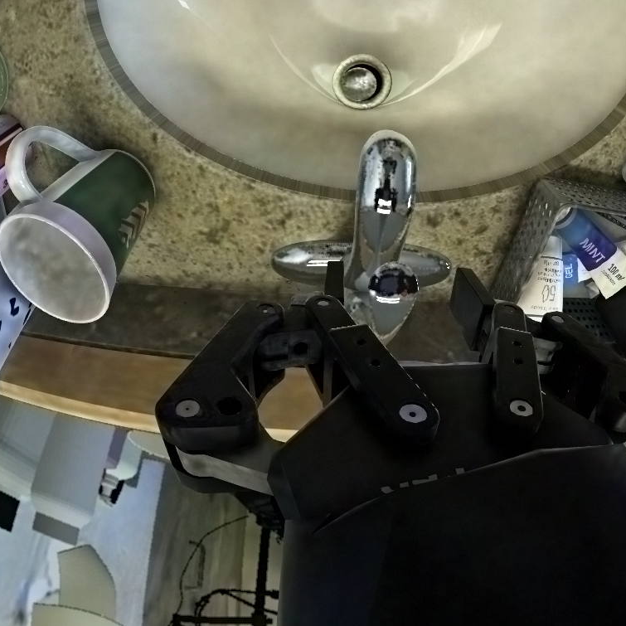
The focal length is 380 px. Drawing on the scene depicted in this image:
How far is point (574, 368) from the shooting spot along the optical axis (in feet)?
0.36

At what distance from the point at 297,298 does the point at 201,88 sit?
253mm

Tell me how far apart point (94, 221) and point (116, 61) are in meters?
0.13

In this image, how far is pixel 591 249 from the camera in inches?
9.96

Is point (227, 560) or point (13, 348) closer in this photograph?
point (227, 560)

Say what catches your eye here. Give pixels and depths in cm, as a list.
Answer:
- mug (97, 232): 19.7 cm

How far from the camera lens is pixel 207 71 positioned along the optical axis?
28.5cm

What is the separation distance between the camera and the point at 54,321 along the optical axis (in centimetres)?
31.9

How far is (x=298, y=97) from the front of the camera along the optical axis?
345 mm

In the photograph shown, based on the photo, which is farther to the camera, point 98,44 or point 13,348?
point 13,348

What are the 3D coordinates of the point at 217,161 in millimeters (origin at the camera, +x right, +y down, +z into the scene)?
(-73, -110, 260)

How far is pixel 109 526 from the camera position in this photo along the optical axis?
0.22 m

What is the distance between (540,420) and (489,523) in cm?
4.6

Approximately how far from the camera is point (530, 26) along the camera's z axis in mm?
243

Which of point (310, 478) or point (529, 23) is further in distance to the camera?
point (529, 23)

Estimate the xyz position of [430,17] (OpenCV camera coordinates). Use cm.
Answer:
(10.8, -28.4, 27.5)

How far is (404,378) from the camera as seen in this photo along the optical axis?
3.35 inches

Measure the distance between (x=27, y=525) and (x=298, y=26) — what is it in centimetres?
49.8
